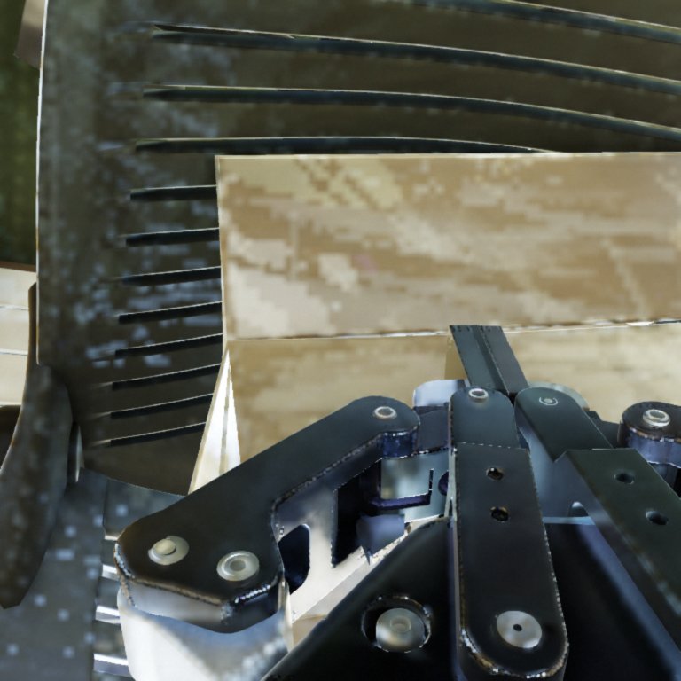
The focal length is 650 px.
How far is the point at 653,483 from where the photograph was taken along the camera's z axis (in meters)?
0.095

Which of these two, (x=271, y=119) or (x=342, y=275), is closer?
(x=342, y=275)

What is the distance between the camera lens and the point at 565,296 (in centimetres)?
25.8

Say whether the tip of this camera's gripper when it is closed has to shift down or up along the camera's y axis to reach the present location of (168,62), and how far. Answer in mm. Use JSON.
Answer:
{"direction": "up", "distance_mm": 126}

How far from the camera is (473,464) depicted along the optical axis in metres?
0.098

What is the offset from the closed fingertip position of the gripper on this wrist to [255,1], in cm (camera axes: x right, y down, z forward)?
(-7.0, -14.9, 10.6)

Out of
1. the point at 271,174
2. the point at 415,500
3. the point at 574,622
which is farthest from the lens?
the point at 271,174

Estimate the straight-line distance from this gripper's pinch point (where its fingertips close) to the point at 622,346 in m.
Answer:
0.092

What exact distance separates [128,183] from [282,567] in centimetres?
27.0

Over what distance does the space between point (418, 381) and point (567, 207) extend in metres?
0.157

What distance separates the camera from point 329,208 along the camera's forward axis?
11.51 inches

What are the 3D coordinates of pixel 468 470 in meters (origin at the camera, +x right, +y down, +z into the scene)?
(0.019, 0.019, 0.097)

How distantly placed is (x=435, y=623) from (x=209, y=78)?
27.3cm

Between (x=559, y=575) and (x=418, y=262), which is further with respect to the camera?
(x=418, y=262)

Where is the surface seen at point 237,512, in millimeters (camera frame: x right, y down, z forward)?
(-15, 25, 94)

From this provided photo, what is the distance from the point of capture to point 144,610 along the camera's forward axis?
3.30 inches

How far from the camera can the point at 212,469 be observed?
0.233m

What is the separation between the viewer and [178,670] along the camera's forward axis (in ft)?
0.271

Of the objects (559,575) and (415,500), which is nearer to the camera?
(559,575)

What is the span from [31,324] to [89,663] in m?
0.187

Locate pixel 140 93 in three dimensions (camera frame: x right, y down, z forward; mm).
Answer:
(-88, -109, 289)

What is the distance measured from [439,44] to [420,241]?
0.111 metres

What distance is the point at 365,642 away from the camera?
0.252 feet

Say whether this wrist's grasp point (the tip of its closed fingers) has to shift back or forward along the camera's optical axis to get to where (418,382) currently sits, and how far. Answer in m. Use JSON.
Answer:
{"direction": "forward", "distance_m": 0.029}

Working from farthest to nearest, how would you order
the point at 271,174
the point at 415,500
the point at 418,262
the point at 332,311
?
1. the point at 271,174
2. the point at 418,262
3. the point at 332,311
4. the point at 415,500

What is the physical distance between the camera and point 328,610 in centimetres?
36.6

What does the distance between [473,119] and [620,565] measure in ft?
1.029
